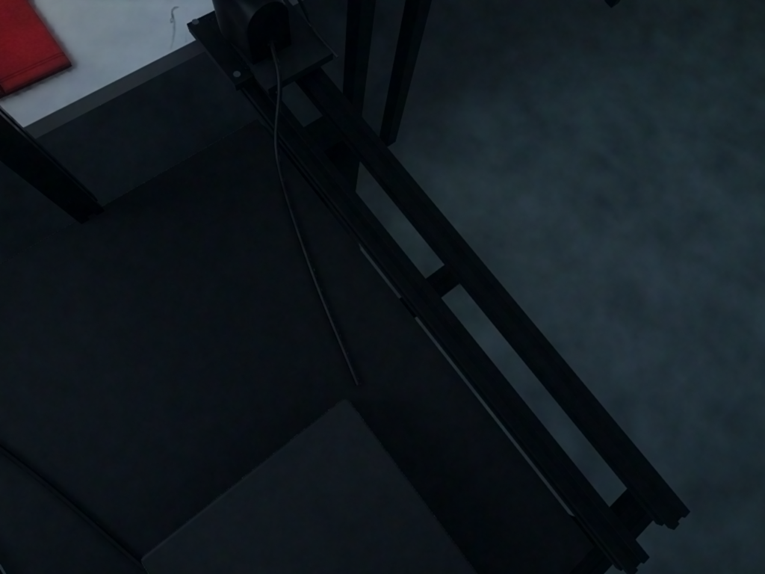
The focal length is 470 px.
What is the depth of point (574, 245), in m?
1.459
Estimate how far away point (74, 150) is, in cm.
135.1
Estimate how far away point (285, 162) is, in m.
0.610
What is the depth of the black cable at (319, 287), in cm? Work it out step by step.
Physical size: about 27.0 cm
Edge pixels: (280, 183), (356, 385)
Size in the image = sqrt((356 - 280)^2 + (385 - 183)^2) = 216 px
Depth = focal length * physical size / size in the image = 470 * 27.0 / 216 = 58.8 cm
